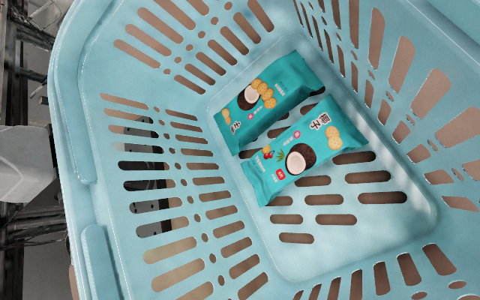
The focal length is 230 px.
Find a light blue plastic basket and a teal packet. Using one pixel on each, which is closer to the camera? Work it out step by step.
Light blue plastic basket: pixel (69, 83), depth ≈ 20.0 cm
Teal packet: pixel (261, 100), depth ≈ 24.8 cm
Compare the depths: 20.0 < 24.8
Closer: light blue plastic basket
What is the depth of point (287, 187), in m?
0.258
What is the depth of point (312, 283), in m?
0.224
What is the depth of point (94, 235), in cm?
15.0
